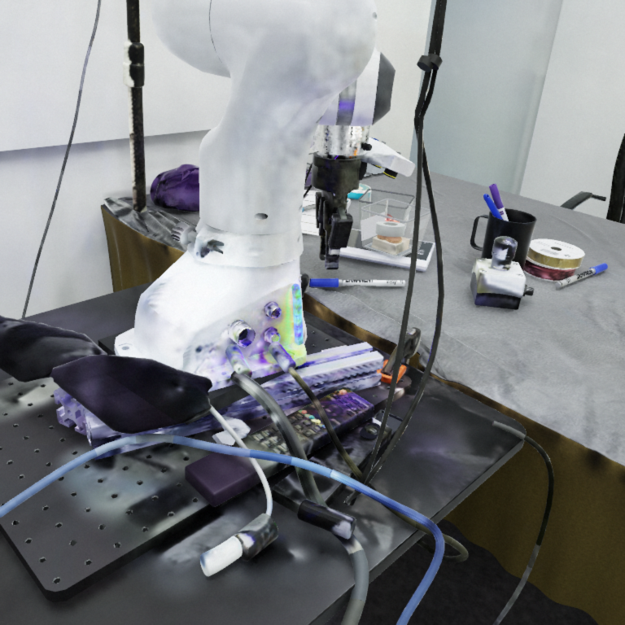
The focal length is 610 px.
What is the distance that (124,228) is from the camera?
1.233 meters

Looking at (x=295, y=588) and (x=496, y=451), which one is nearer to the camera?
(x=295, y=588)

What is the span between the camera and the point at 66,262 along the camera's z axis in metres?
1.313

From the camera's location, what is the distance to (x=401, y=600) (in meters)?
1.315

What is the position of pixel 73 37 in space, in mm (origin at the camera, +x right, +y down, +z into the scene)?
(-447, -514, 1134)

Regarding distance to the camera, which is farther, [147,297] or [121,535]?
[147,297]

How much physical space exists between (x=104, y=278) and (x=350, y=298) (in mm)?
719

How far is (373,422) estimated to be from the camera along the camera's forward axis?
0.666 meters

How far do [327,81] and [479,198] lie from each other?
44.79 inches

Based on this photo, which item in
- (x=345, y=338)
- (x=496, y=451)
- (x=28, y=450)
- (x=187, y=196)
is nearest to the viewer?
(x=28, y=450)

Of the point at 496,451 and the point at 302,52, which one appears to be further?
the point at 496,451

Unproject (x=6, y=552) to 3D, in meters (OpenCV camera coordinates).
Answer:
(-0.250, 0.197, 0.496)

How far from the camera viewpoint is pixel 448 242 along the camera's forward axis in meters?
1.246

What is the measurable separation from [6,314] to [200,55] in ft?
2.961

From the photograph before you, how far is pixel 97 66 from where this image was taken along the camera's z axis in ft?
3.883

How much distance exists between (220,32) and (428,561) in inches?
49.50

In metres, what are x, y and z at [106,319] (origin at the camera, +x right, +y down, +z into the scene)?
(-0.291, 0.010, 0.854)

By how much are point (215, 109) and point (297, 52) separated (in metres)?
0.983

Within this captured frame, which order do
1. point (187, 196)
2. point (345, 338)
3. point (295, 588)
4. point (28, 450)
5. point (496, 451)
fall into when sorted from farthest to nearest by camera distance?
point (187, 196), point (345, 338), point (496, 451), point (28, 450), point (295, 588)

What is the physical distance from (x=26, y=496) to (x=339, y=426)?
29.8 centimetres

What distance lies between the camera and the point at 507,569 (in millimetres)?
811

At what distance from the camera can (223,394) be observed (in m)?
0.604

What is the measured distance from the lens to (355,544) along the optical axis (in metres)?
0.512
